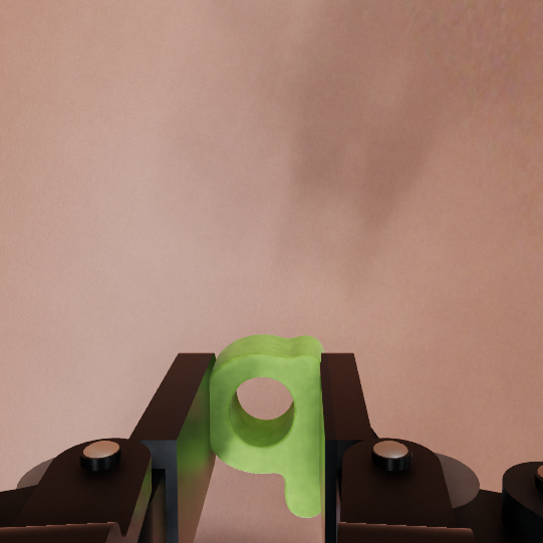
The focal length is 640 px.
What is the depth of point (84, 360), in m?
0.201
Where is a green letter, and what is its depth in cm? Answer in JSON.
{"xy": [298, 368], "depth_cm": 11.5}
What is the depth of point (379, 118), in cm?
19.5
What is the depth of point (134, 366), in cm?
20.2
